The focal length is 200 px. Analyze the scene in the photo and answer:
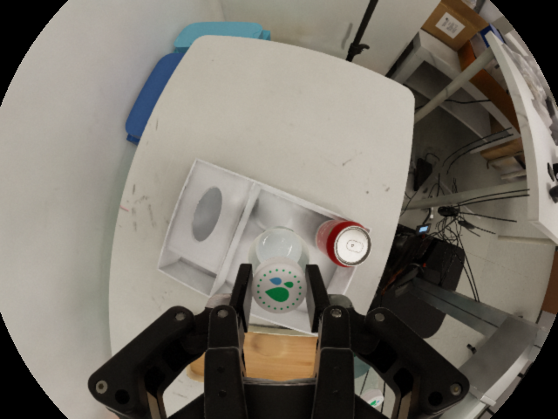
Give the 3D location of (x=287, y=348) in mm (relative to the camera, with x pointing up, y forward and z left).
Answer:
(-290, 359, -17)

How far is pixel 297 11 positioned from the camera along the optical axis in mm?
540

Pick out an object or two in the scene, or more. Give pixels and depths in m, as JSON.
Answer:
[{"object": "red drink can", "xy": [352, 243], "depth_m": 0.256}]

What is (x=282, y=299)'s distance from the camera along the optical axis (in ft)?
0.349

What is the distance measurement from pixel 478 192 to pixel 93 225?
116.8 cm

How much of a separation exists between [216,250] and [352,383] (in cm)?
27.9

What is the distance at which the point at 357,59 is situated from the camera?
0.722 m

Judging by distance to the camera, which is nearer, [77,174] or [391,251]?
[77,174]

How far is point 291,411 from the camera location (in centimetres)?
4.0

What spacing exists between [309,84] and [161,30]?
0.500m

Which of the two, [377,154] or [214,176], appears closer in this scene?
[214,176]

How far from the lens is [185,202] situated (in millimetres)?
297

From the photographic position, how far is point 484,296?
0.887 m

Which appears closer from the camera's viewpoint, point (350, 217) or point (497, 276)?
point (350, 217)

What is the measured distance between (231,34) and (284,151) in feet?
1.437

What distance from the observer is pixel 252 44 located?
0.386 metres

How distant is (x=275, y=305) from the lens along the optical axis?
10.6cm

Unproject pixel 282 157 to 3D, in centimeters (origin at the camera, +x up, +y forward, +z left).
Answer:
(9.8, 37.7, -0.7)
